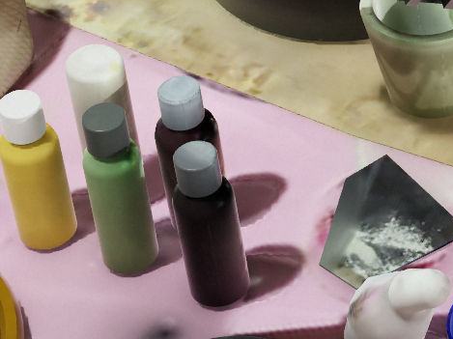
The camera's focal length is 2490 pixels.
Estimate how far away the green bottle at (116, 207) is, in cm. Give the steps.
Real size: about 3.2 cm
Edge pixels: (92, 213), (149, 201)
Size in pixels = sqrt((149 - 92)^2 + (213 - 201)^2) = 58 px
Distance from the camera = focal length * real size / size in pixels = 2490 * 3.2 / 58 = 137.4 cm
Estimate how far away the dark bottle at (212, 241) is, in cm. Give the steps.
Real size: about 3.4 cm
Edge pixels: (181, 248), (242, 236)
Size in pixels = sqrt((242 - 181)^2 + (248 - 236)^2) = 62 px
Distance from the camera = focal length * real size / size in pixels = 2490 * 3.4 / 62 = 136.5 cm
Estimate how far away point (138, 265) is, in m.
1.40
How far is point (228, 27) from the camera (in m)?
1.56
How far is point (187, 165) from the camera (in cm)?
131.5
